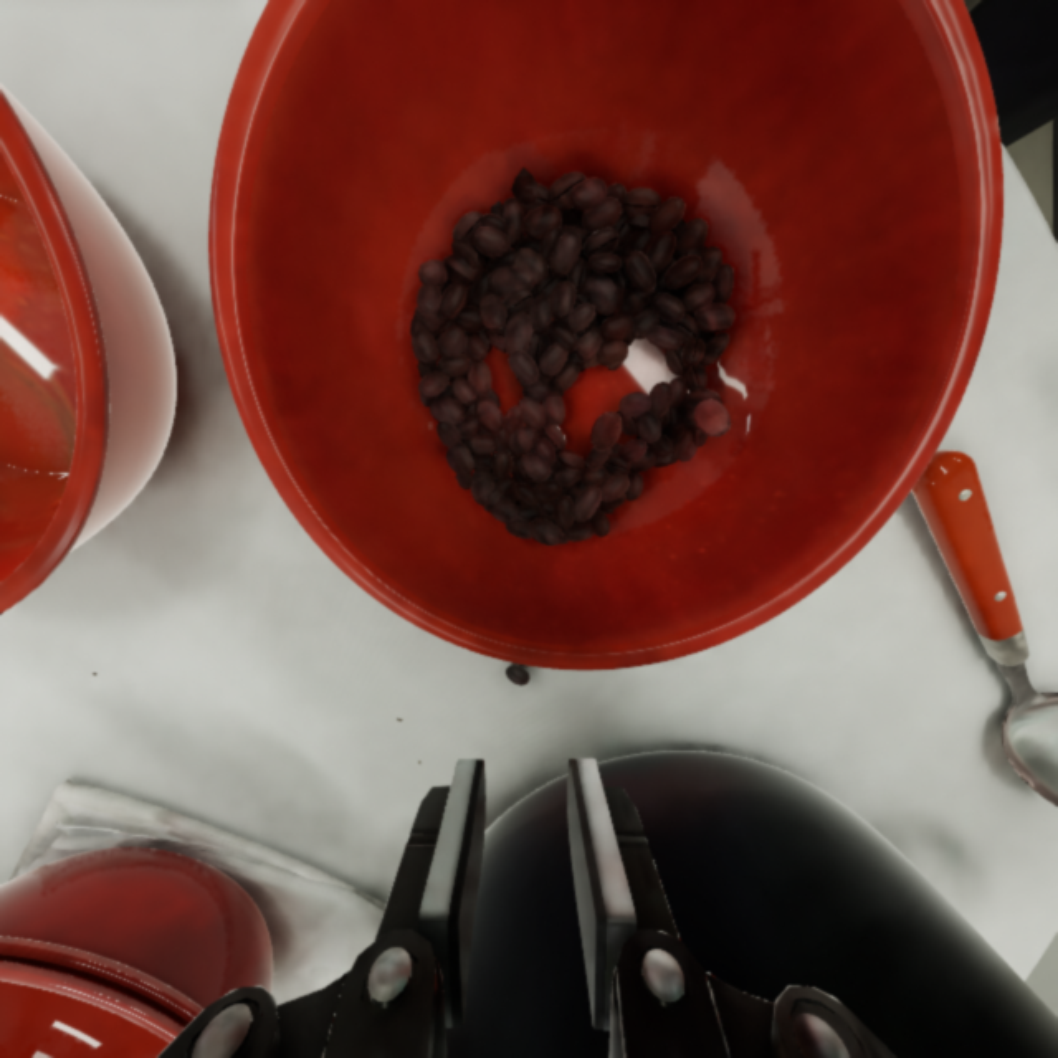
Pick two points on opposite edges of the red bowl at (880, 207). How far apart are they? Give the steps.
True size ≈ 16.3 cm
Edge pixels: (216, 335), (984, 335)
Size in pixels = 984 − 216 = 768 px
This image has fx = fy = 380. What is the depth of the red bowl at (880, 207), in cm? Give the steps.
Distance from the camera = focal length × true size / size in pixels = 380 × 16.3 / 768 = 8.1 cm
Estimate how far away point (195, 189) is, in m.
0.12
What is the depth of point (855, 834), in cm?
13.9
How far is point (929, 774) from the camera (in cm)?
18.2
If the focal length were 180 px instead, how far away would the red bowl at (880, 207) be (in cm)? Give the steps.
Distance from the camera = focal length × true size / size in pixels = 180 × 16.3 / 768 = 3.8 cm
